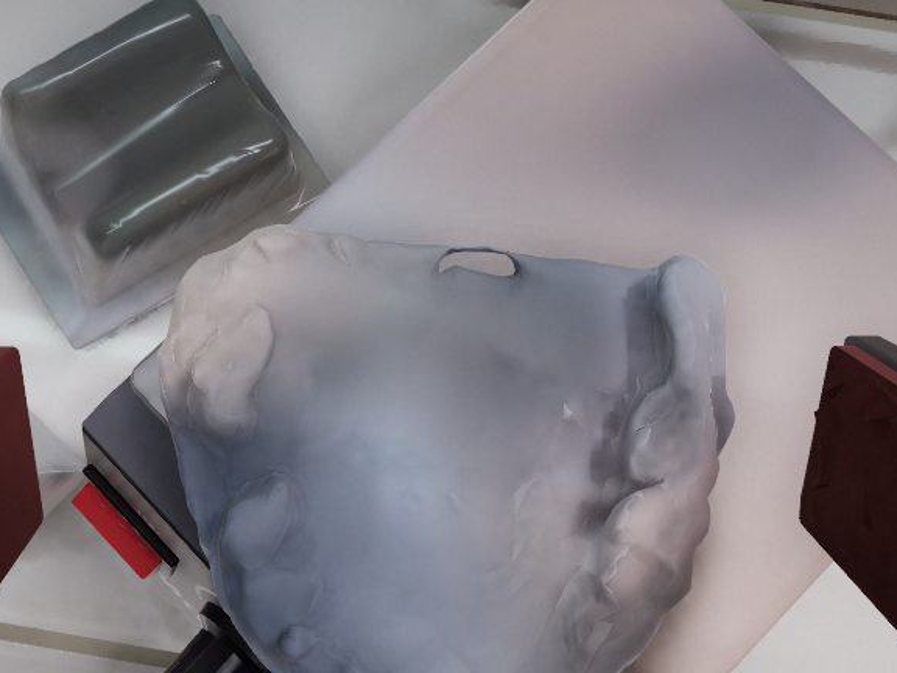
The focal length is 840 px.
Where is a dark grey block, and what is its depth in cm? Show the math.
Location: (154, 109)
Edge pixels: (6, 242), (262, 80)
Size in the image = √((262 - 6)² + (242 - 80)²) = 303 px
True size ≈ 7.4 cm
Distance = focal length · true size / size in the image = 840 · 7.4 / 303 = 20.5 cm
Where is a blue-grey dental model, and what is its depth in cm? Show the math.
Location: (495, 449)
Edge pixels: (176, 448), (722, 448)
Size in the image = 722 - 176 = 546 px
True size ≈ 6.5 cm
Distance = focal length · true size / size in the image = 840 · 6.5 / 546 = 10.0 cm
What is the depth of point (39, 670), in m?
0.194
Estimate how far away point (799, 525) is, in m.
0.116
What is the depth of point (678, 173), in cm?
12.3
